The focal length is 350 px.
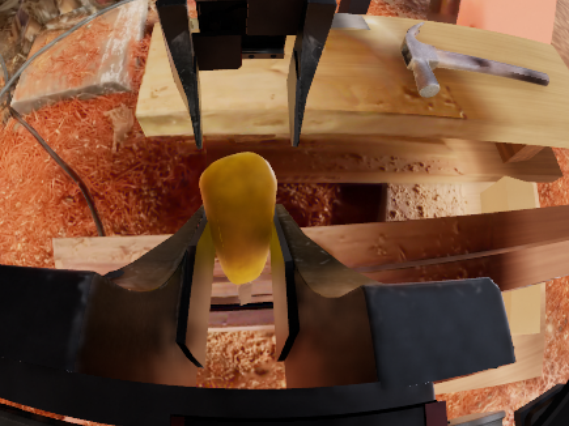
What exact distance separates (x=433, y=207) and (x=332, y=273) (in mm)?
544

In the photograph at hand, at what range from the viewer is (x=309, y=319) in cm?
7.3

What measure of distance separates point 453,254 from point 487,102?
0.735 feet

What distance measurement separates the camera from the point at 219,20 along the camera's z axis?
0.805 ft

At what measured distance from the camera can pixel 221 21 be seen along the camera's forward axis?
253 millimetres

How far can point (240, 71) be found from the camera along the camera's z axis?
390 mm

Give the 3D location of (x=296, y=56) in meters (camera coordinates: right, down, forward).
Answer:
(0.011, -0.122, 0.259)

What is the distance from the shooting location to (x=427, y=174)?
551 mm

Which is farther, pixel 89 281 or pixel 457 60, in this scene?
pixel 457 60

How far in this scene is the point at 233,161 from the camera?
0.101m

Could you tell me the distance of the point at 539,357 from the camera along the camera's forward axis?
49.6cm

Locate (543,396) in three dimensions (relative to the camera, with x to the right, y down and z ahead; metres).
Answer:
(0.299, 0.208, 0.289)

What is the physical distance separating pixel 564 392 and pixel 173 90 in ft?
1.360

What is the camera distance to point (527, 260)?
380 mm

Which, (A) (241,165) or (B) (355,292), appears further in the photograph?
(A) (241,165)

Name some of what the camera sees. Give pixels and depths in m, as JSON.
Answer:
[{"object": "thin curved cable", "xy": [92, 201], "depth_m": 0.563}, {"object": "wooden block", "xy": [93, 58], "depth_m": 0.594}, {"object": "yellow handled chisel", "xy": [246, 197], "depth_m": 0.099}]

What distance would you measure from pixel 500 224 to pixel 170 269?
1.415 feet

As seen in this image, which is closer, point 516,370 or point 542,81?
point 542,81
